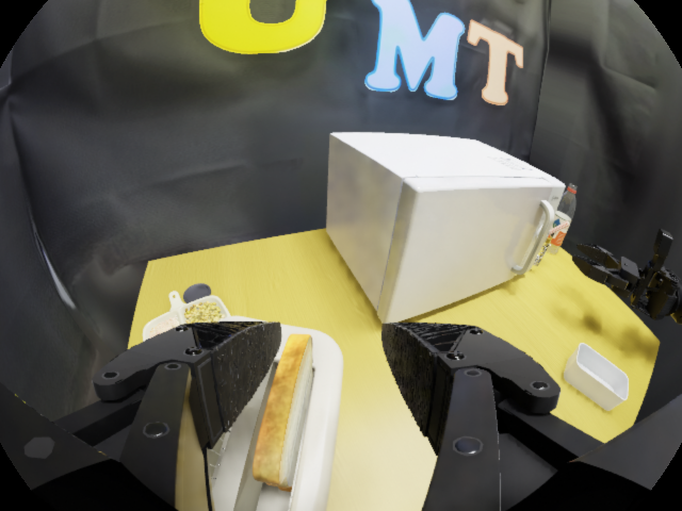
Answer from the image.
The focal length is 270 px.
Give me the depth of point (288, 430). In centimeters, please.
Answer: 13.4
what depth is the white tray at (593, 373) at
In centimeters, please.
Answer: 31.8
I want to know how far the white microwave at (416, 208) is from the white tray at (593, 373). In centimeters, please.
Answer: 49.2
